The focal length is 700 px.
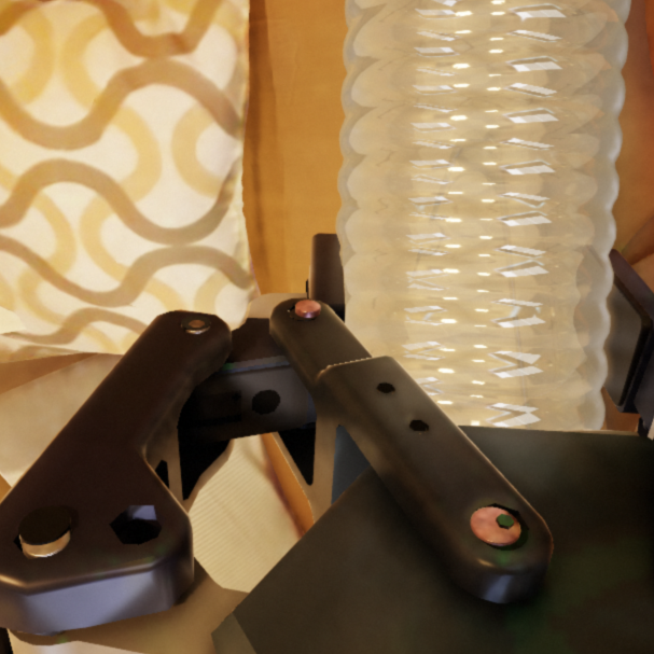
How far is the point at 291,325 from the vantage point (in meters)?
0.118

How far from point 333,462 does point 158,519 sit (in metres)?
0.030

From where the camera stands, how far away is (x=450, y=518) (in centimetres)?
7.7

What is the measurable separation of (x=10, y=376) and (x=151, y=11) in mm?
604

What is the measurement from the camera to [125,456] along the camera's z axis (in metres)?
0.089

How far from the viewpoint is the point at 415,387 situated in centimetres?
9.8

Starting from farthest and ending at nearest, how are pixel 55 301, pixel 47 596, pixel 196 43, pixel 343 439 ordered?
pixel 55 301, pixel 196 43, pixel 343 439, pixel 47 596

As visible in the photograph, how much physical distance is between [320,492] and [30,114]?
610 mm

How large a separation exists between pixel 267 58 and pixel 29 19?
20.7 cm

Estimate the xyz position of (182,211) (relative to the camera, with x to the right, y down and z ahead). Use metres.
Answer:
(-0.130, -0.104, 0.633)

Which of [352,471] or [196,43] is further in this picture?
[196,43]

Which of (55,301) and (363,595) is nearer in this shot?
(363,595)

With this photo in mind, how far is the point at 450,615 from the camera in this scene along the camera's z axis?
73mm

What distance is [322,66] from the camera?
61.4cm

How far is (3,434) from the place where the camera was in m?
0.875

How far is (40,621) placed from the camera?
75mm

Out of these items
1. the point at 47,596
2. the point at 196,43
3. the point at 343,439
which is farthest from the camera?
the point at 196,43

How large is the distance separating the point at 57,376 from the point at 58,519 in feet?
2.880

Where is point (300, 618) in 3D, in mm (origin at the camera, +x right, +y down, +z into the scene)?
(-3, 30, 73)

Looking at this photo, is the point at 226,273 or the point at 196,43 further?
the point at 226,273

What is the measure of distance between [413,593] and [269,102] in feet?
2.157

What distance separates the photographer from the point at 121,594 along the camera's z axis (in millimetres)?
76

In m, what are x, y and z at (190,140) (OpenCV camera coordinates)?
(-0.122, -0.166, 0.621)
